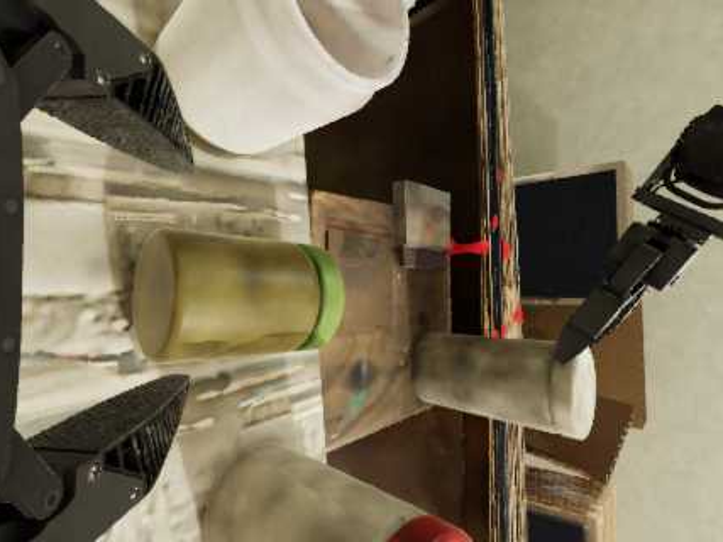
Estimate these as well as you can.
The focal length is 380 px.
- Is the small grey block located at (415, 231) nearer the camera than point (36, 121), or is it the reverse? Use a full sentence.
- Between the small grey block located at (415, 231) and point (36, 121), the one more in the foreground is point (36, 121).
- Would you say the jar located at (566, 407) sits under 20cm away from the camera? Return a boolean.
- False
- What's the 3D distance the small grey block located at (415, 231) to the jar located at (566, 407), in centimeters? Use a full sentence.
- The small grey block located at (415, 231) and the jar located at (566, 407) are 26.3cm apart.
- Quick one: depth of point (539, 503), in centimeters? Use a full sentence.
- Along the camera's viewing axis, point (539, 503) is 125.4cm out.
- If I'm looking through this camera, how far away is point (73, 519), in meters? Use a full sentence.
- Looking through the camera, point (73, 519) is about 0.096m away.
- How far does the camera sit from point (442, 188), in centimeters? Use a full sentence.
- Point (442, 188) is at a depth of 64.3cm.
